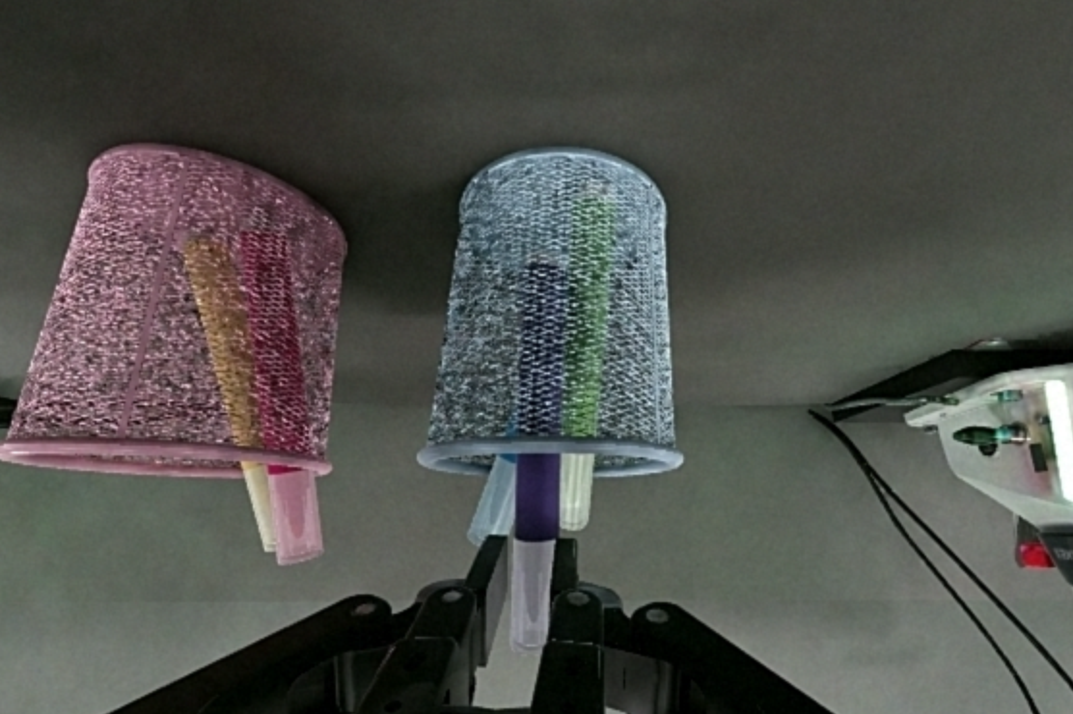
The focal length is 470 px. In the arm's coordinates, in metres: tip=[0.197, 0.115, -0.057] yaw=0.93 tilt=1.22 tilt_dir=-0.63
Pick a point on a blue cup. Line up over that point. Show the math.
Blue cup: pixel (635, 186)
Spot straight below the gripper: (535, 535)
Gap right in the image ≈ 0.036 m
Gap up in the image ≈ 0.024 m
Image right, in the arm's axes = (cos(yaw), sin(yaw)) = (cos(0.93), sin(0.93)) = (0.598, 0.802)
Image up, in the arm's axes = (-sin(yaw), cos(yaw)) = (-0.802, 0.598)
Move = gap right * image right + gap up * image up = 0.036 * (0.598, 0.802) + 0.024 * (-0.802, 0.598) = (0.002, 0.043) m
New position = tip + move = (0.197, 0.115) + (0.002, 0.043) = (0.199, 0.158) m
Length of the move = sqrt(0.002^2 + 0.043^2) = 0.043 m
Lined up already (within 0.02 m)? 0.043 >= 0.02, so no
